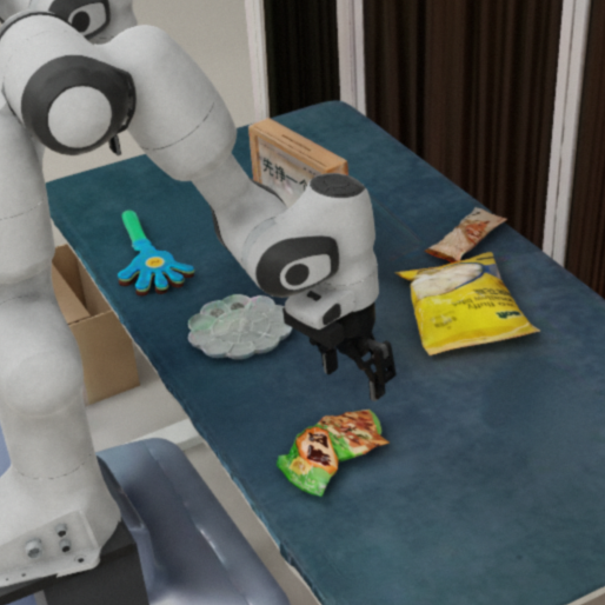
I'd like to know the distance between the flower shaped palette located at (248, 333) and the green snack bag located at (324, 451). 0.34 m
Which has more distance from the camera: the green snack bag located at (324, 451) or pixel (421, 59)? pixel (421, 59)
Compute the depth of pixel (509, 543) in camera coordinates. 1.60 m
How far apart, point to point, are pixel (570, 419) and the yellow snack bag located at (461, 290)? 0.30 m
Which one is less deep in the scene, the flower shaped palette located at (248, 333) or pixel (518, 460)? pixel (518, 460)
How far are pixel (509, 543) and pixel (68, 223) from each other? 1.14 m
Estimate, in the real 3D scene, the distance from pixel (421, 59) to pixel (439, 99). 0.09 m
Along the viewing direction, how far away is the yellow snack bag located at (461, 290)? 1.99 m
